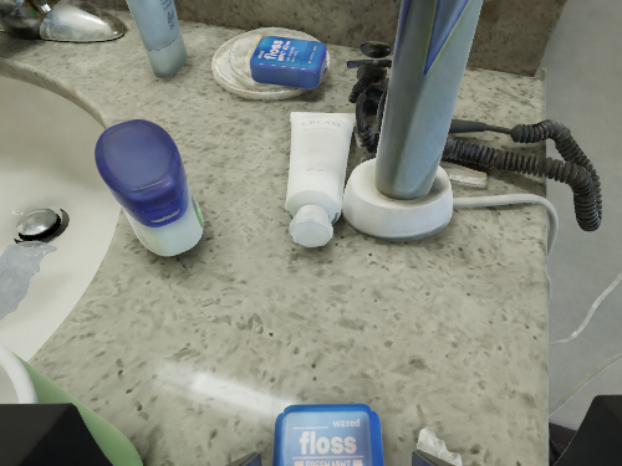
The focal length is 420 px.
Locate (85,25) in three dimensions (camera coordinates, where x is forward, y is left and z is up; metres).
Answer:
(0.360, 0.189, 0.175)

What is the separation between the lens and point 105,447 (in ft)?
0.426

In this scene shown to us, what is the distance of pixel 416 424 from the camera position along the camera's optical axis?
0.172 m

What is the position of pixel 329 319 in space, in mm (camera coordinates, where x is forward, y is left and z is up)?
(202, -9, -42)

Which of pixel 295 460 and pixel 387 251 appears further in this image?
pixel 387 251

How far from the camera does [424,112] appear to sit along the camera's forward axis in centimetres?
17.2

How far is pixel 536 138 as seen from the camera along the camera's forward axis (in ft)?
0.837

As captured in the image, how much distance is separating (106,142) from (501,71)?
289 mm

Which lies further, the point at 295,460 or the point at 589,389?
the point at 589,389

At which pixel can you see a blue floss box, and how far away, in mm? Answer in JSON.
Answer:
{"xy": [310, 65], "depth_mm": 294}

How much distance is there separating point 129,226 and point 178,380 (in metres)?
0.098

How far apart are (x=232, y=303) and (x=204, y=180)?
0.090 metres

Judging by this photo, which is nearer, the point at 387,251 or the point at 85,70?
the point at 387,251

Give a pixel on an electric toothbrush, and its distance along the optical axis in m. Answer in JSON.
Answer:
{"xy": [450, 8], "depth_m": 0.139}

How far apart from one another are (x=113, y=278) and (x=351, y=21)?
0.859ft

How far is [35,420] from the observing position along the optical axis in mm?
48

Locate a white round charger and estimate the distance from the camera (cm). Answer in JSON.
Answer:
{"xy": [382, 220], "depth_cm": 21.6}

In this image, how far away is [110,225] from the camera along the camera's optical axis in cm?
42.0

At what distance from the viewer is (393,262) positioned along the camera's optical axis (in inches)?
8.67

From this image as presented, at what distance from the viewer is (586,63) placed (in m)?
0.316
